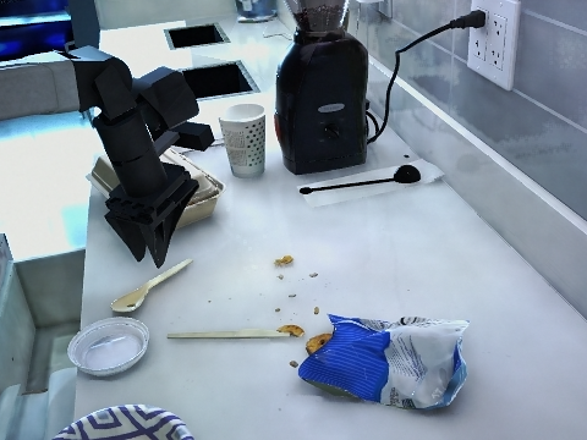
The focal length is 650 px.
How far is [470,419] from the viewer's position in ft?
2.140

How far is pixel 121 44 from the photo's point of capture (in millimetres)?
2036

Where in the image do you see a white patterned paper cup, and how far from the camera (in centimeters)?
(248, 150), 112.2 centimeters

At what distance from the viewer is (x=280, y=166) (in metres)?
1.188

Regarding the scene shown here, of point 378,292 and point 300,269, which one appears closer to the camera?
point 378,292

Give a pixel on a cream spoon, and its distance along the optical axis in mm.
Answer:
(133, 301), 857 mm

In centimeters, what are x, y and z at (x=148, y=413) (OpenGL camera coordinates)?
(-14.2, -19.0, -63.6)

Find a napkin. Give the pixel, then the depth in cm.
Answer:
[323, 197], 107.2 cm

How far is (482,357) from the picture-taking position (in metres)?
0.727

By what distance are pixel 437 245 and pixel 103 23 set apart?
5.533ft

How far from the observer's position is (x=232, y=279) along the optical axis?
2.920ft

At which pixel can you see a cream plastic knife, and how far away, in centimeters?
[250, 334], 78.2 centimeters

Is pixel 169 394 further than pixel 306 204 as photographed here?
No

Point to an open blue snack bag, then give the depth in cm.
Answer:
[379, 367], 68.9 cm

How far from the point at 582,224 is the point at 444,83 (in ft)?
1.287

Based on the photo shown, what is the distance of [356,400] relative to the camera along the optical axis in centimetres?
68.4

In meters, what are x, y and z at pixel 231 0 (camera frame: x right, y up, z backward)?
(-0.216, 0.767, -2.268)

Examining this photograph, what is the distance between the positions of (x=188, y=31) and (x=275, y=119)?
3.880 feet

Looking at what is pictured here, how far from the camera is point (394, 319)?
79.4cm

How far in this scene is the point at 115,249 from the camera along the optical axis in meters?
0.977

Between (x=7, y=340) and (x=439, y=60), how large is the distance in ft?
3.222

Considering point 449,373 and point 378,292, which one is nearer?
point 449,373

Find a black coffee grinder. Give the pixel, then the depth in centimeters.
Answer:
(330, 59), 104.4 centimeters
